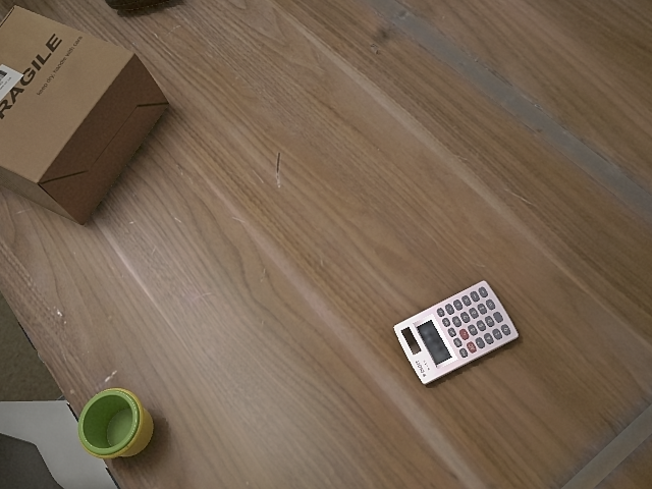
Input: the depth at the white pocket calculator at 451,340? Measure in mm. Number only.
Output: 588
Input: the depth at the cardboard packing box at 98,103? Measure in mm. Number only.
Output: 666
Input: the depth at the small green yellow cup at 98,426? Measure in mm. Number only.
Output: 609
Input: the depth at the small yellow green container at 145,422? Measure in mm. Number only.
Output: 600
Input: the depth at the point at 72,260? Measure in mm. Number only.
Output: 703
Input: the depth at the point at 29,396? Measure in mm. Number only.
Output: 1623
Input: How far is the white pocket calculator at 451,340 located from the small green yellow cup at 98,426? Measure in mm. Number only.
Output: 296
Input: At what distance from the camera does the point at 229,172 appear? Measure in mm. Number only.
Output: 709
